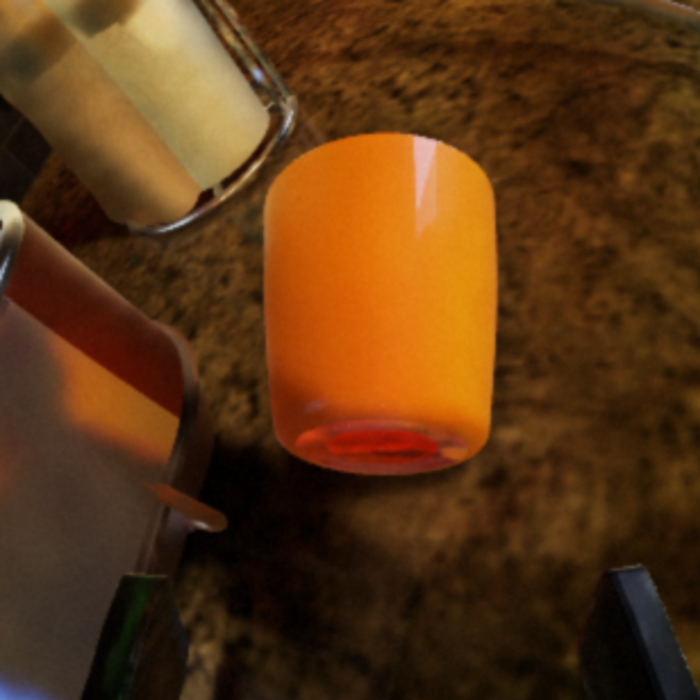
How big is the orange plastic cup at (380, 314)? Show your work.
Actual size ≈ 9.8 cm
Edges: (380, 134), (380, 475)
Apparent size = 475 − 134 = 341 px
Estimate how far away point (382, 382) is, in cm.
13.7
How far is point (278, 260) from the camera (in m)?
0.165
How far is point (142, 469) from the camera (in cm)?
15.1
